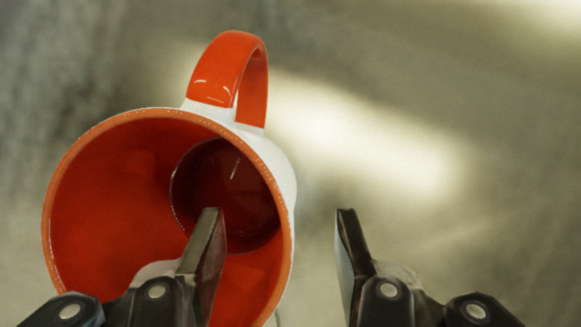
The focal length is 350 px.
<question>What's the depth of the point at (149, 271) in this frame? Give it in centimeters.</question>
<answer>10 centimeters</answer>
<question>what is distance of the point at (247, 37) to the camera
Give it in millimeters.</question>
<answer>137 millimeters</answer>
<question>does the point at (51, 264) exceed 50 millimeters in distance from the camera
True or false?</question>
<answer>True</answer>
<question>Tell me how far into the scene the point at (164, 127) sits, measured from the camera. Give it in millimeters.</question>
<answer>135 millimeters</answer>
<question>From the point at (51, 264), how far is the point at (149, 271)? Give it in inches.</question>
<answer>2 inches</answer>
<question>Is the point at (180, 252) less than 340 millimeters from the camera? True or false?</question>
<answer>True</answer>
